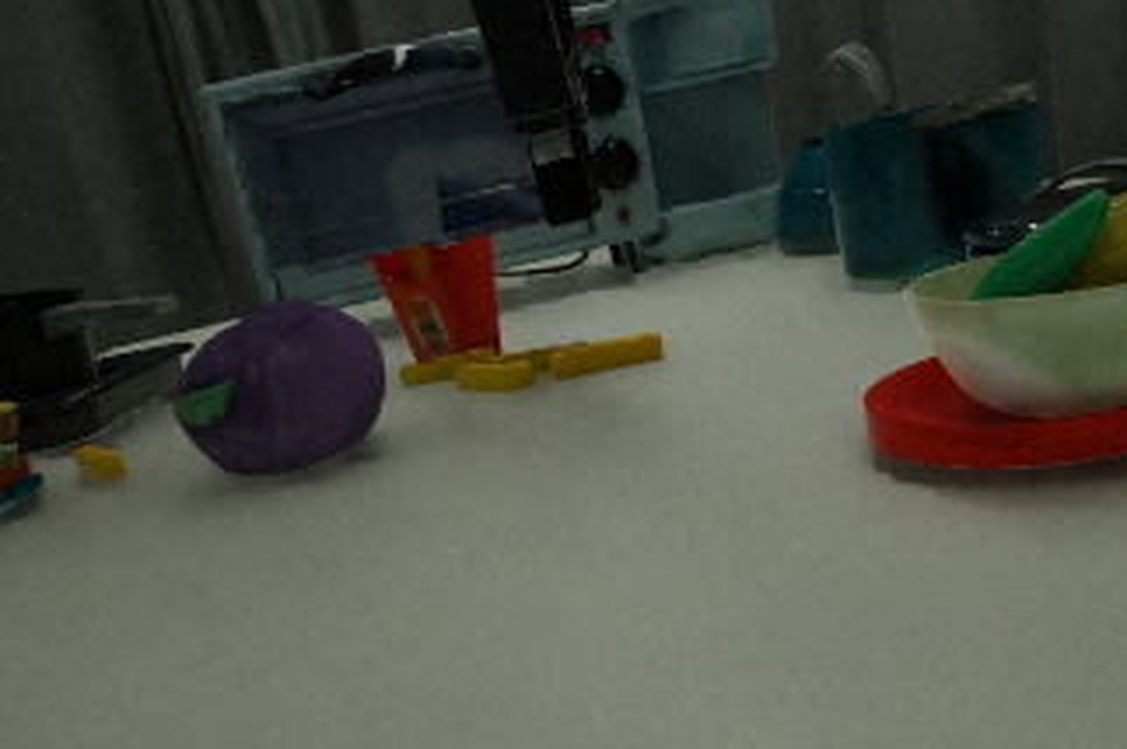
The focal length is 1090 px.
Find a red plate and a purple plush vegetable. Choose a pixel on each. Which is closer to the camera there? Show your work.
Red plate: at (904, 425), depth ≈ 27.4 cm
Purple plush vegetable: at (281, 362), depth ≈ 41.4 cm
Comparison: 27.4 < 41.4
Closer: red plate
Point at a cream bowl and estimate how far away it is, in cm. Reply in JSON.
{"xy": [1034, 355], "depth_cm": 24.6}
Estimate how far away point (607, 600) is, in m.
0.243
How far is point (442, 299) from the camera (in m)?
0.580
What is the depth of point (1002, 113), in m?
0.533
